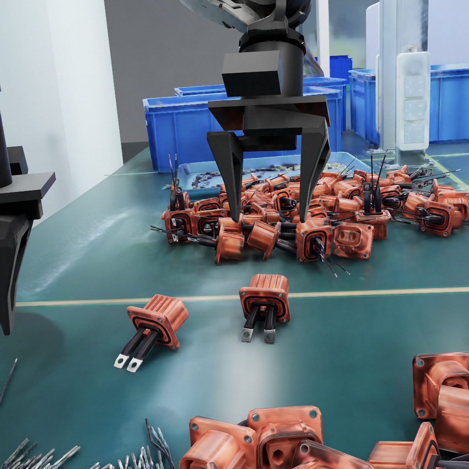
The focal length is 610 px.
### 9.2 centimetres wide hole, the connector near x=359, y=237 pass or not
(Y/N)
Y.

